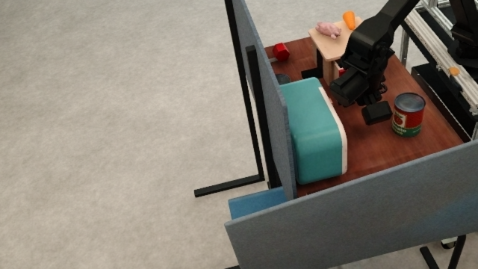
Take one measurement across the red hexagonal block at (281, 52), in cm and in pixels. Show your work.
Physical size ≈ 5.4 cm
Edges: (277, 44), (285, 60)
Size in pixels = √((285 - 277)² + (60 - 44)²) = 18 px
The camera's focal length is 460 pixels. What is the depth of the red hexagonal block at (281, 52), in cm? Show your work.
Distance = focal length · physical size / size in pixels = 460 · 5.4 / 18 = 138.0 cm
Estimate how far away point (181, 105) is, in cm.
237.3
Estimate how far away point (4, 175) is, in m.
2.21
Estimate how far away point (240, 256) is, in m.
0.98
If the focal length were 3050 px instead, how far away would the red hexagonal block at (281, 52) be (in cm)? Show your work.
Distance = focal length · physical size / size in pixels = 3050 · 5.4 / 18 = 915.0 cm
